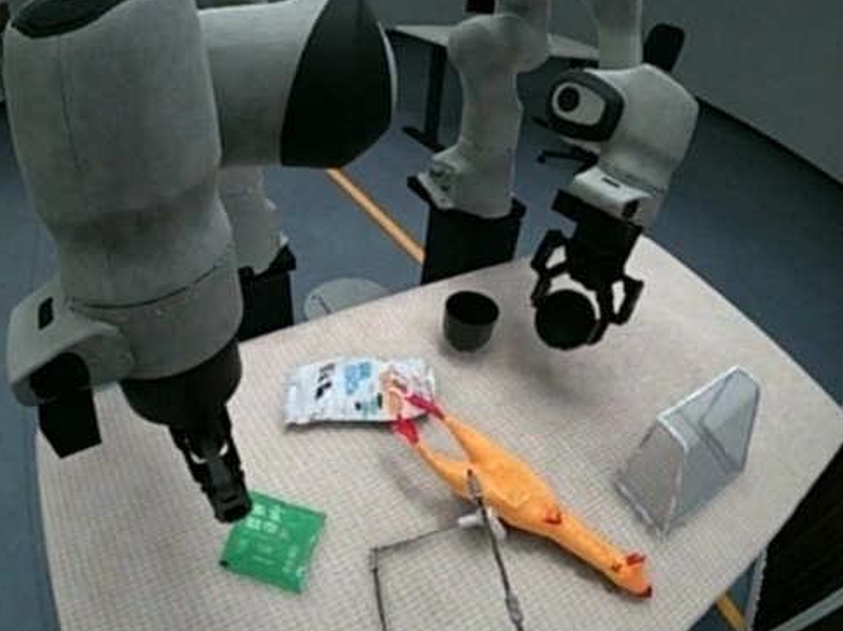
Compare the depth of the white toy goal at <696, 429> and the black cup at <478, 320>. Which is farther? -> the black cup
Determine the physical width of the black cup at <478, 320>. Use inches. -> roughly 2.8 inches
Farther one, the white snack bag at <374, 384> or the orange rubber chicken at <520, 483>? -> the white snack bag
Depth reading at the black dish at <556, 331> in inches? -> roughly 25.1 inches
Which of the two, the silver wire stand at <483, 514> or the green packet at <260, 545>, is further from the camera? -> the green packet
How long would a straight line from the black dish at <556, 331> to the white snack bag at <374, 384> be in inches? -> roughly 9.6 inches
